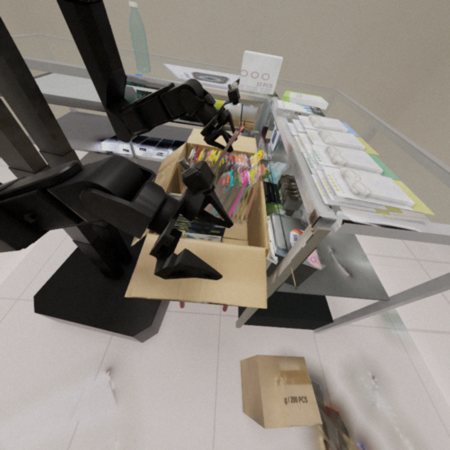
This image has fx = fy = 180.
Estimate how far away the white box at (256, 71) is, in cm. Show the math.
Physical size ≈ 17.1 cm
Opposite edges: (241, 69), (278, 75)
Apparent size = √((278 − 241)² + (75 − 69)²) = 37 px
Depth = focal length × physical size / apparent size = 180 × 17.1 / 37 = 83.2 cm
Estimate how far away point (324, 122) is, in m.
0.61
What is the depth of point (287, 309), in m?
1.01
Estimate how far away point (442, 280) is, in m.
0.56
